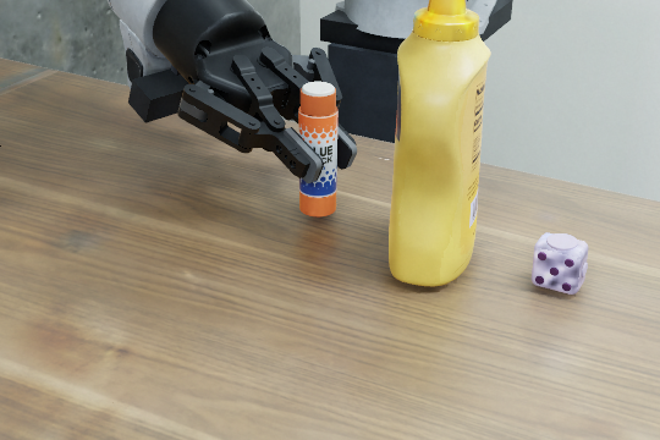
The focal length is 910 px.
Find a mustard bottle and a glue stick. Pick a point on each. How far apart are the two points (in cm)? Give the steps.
Mustard bottle: at (454, 121), depth ~ 54.7 cm
Glue stick: at (315, 204), depth ~ 66.1 cm
Difference across the image ~ 10.4 cm
Depth difference = 66.1 - 54.7 = 11.4 cm
Total distance = sqrt(difference across the image**2 + depth difference**2) = sqrt(10.4**2 + 11.4**2) = 15.4 cm
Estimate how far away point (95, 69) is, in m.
1.34
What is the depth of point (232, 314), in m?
0.57
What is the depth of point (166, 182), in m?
0.73
